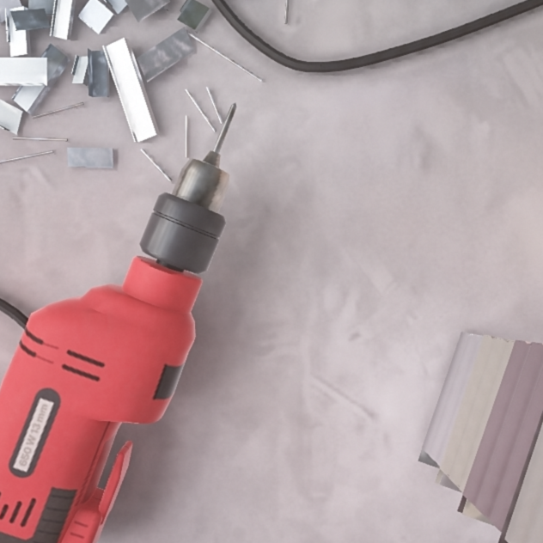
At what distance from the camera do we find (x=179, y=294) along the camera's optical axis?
333 millimetres

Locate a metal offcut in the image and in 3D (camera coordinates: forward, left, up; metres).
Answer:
[132,103], at (0.387, 0.084, 0.102)

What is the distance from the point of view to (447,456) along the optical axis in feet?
1.083

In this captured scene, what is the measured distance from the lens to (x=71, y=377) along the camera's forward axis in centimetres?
31.6

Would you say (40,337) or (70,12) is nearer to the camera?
(40,337)

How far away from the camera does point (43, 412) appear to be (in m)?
0.317

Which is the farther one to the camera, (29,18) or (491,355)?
(29,18)

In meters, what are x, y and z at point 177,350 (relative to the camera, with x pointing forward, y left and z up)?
(0.330, 0.049, -0.041)

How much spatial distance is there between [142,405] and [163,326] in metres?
0.041

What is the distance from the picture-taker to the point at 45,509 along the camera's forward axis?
326mm

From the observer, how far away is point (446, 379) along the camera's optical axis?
1.255ft

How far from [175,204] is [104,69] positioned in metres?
0.119

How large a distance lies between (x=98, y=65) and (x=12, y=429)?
21.7 centimetres

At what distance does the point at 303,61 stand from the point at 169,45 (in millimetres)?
82

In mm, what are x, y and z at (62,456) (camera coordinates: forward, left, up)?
(320, 106, -93)

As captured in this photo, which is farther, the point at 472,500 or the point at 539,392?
the point at 472,500

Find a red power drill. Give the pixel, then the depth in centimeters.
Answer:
(79,353), 31.6 centimeters

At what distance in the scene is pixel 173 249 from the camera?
0.329 meters

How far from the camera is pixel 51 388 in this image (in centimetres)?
31.6
